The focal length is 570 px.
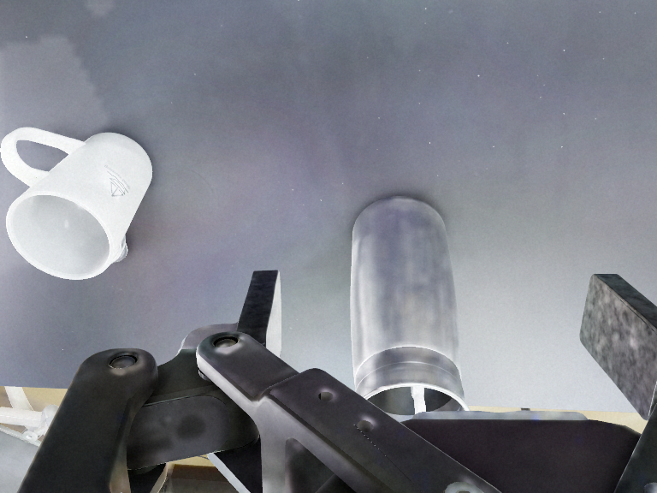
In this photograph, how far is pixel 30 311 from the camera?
2.232 feet

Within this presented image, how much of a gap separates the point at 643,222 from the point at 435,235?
0.708 feet

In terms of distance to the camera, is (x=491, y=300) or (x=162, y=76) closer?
(x=162, y=76)

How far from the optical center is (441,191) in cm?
55.0

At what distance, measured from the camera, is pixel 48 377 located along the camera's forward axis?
750mm

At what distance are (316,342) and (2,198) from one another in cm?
37.3

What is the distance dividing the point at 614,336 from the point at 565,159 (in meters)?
0.42

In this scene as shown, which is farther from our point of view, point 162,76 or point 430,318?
point 162,76

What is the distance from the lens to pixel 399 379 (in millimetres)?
379

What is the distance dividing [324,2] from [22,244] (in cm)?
31.4

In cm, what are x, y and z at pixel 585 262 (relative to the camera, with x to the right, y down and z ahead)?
(26.6, 1.6, 58.9)

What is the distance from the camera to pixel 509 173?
534 millimetres

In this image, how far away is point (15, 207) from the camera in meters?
0.44

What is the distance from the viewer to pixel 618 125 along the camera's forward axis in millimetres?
500

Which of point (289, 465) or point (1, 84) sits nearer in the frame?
point (289, 465)

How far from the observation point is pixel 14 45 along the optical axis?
49.1 centimetres

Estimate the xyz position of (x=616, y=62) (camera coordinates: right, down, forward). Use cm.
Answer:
(23.7, -15.1, 46.9)
